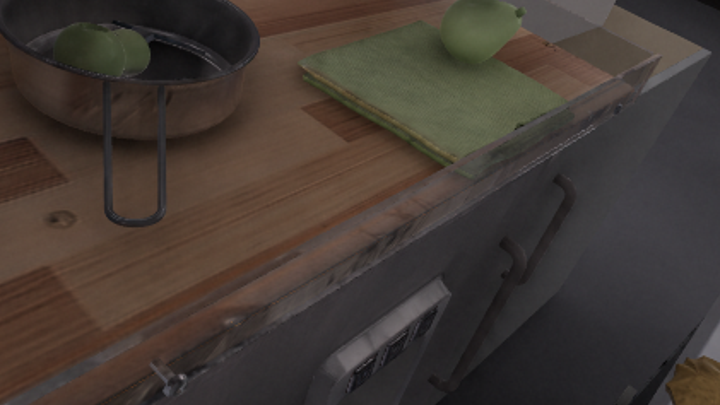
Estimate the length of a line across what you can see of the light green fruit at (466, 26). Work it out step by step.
True size: about 3.7 cm
Endpoints: (441, 19), (509, 39)
Size in pixels = sqrt((509 - 441)^2 + (39 - 19)^2) = 71 px
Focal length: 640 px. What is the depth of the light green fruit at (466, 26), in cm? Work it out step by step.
Distance from the camera = focal length * true size / size in pixels = 640 * 3.7 / 71 = 33.4 cm
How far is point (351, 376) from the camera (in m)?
0.352
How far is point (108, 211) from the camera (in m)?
0.168
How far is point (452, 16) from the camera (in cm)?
33.3
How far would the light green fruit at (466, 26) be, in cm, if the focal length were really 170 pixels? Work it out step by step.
Distance from the camera = focal length * true size / size in pixels = 170 * 3.7 / 71 = 8.9 cm
